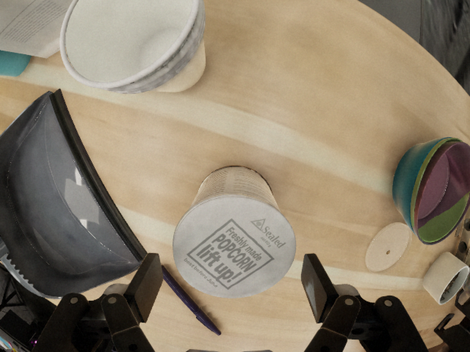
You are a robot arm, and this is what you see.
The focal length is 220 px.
What is the remaining forward travel for the fingers to reach the white cup near (443, 273)?
approx. 4.8 cm
What's the horizontal offset of the white cup near (443, 273) from the tool tip in this view?
right 33.5 cm
In this picture, the purple bowl near (442, 178) is left of the gripper or right?
right
What lateral offset do the fingertips have to make up to be aligned with pixel (298, 345)?
right 10.8 cm
